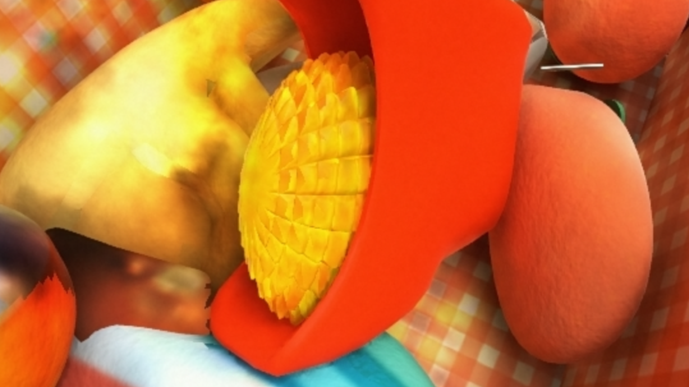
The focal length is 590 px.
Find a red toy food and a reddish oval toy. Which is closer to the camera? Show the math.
Red toy food: at (377, 4), depth ≈ 9.0 cm
Reddish oval toy: at (580, 229), depth ≈ 12.2 cm
Compare the depths: 9.0 < 12.2
Closer to the camera: red toy food
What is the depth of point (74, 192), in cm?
11.7
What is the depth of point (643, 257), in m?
0.12
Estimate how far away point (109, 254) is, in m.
0.11
